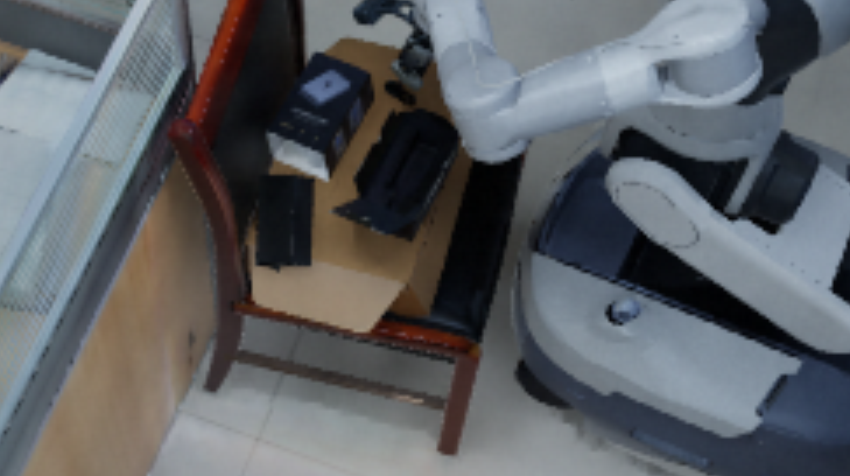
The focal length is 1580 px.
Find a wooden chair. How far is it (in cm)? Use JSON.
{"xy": [253, 22], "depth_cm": 231.8}
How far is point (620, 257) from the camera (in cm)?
283.9
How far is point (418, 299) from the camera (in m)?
2.48
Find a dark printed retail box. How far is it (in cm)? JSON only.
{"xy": [313, 127], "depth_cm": 249.7}
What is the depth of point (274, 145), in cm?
254.1
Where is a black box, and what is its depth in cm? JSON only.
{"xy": [400, 208], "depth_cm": 246.5}
